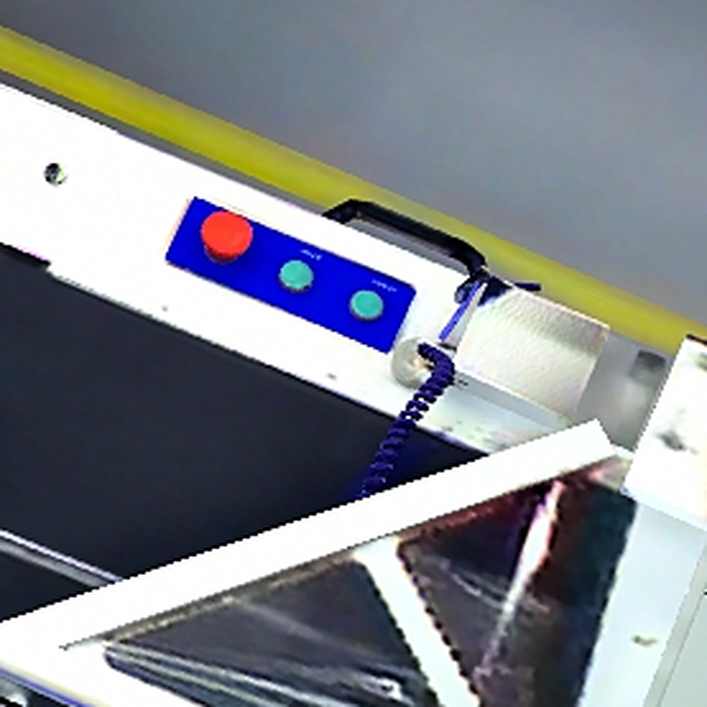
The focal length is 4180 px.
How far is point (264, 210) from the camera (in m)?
3.288
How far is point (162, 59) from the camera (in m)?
4.371
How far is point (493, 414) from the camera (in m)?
3.223
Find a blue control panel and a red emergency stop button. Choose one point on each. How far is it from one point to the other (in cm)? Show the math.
Blue control panel: at (317, 302), depth: about 325.2 cm
Red emergency stop button: at (223, 236), depth: about 323.7 cm
Offset in the image plane: about 9.0 cm
Depth offset = 325.2 - 323.7 = 1.5 cm
Straight-line distance = sqrt(offset in the image plane^2 + depth offset^2) = sqrt(9.0^2 + 1.5^2) = 9.1 cm
